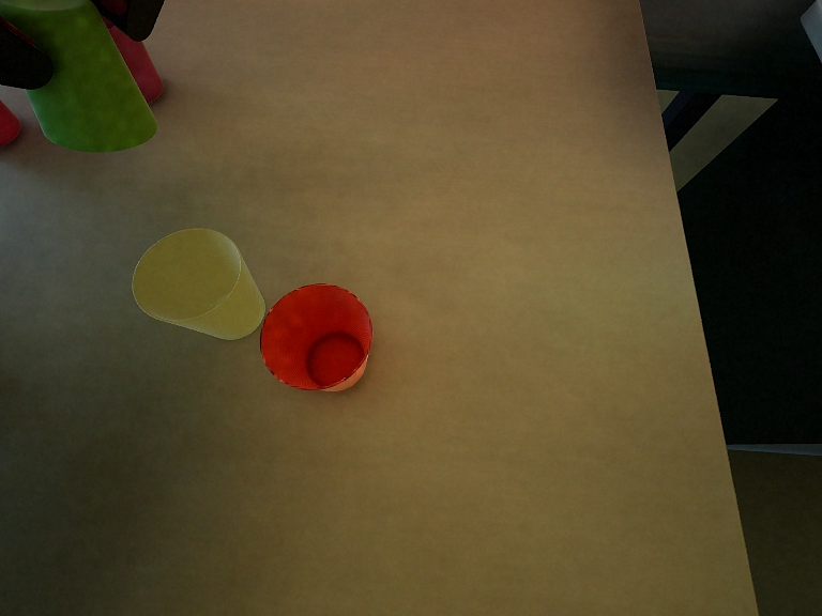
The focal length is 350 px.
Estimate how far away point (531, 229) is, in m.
0.377
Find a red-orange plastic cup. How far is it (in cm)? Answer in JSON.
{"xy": [316, 352], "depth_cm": 31.7}
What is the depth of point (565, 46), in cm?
49.1
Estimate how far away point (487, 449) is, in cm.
29.4
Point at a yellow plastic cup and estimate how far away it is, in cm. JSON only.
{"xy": [191, 270], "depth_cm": 29.6}
